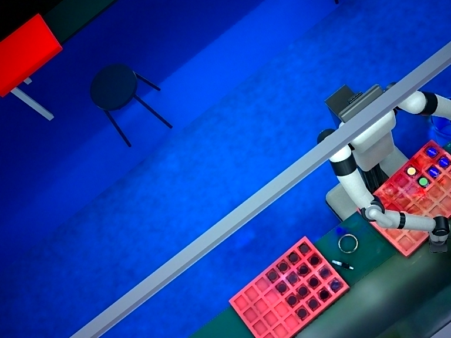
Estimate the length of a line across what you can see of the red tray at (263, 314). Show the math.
Real size ≈ 44.6 cm
Edges: (249, 328), (327, 261)
Size in the image = sqrt((327 - 249)^2 + (328 - 261)^2) = 103 px
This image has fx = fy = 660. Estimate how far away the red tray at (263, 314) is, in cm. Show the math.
Depth = focal length * real size / size in the image = 660 * 44.6 / 103 = 285.8 cm
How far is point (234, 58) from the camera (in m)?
4.27
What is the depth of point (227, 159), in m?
4.04
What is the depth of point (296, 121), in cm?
398.5
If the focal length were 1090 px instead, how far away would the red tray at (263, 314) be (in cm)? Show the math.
Depth = focal length * real size / size in the image = 1090 * 44.6 / 103 = 472.0 cm
